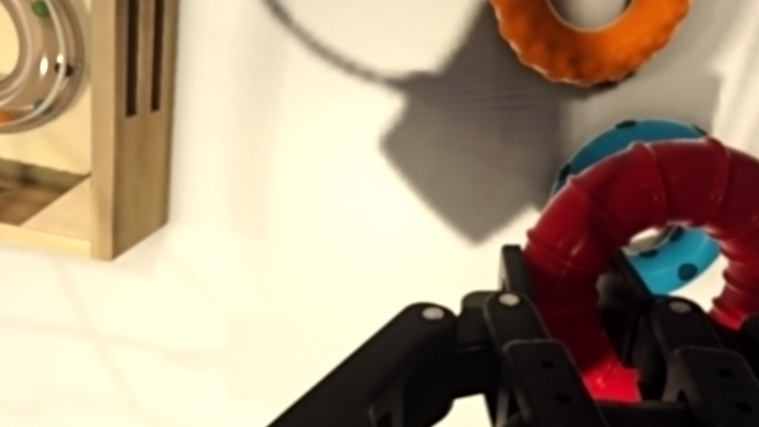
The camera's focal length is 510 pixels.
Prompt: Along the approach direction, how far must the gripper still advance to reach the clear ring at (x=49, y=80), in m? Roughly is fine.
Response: 0.07 m

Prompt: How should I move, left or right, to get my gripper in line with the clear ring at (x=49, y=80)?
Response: Left

